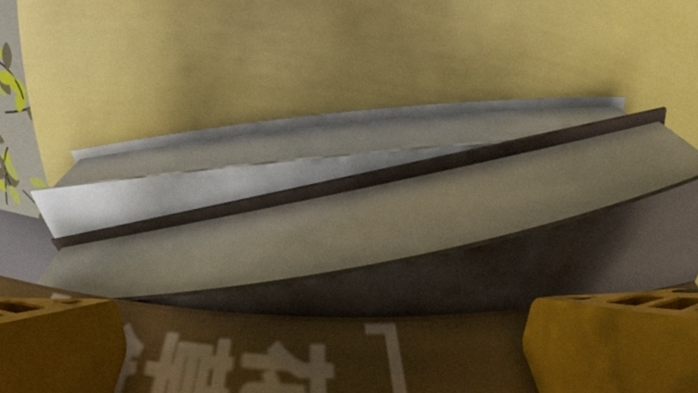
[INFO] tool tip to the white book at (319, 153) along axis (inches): 2.4
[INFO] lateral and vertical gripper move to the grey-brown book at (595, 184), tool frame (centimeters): right: 7.8, up: 3.3
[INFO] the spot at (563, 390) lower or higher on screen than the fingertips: lower
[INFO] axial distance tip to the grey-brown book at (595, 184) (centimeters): 1.5
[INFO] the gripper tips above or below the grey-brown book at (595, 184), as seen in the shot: below
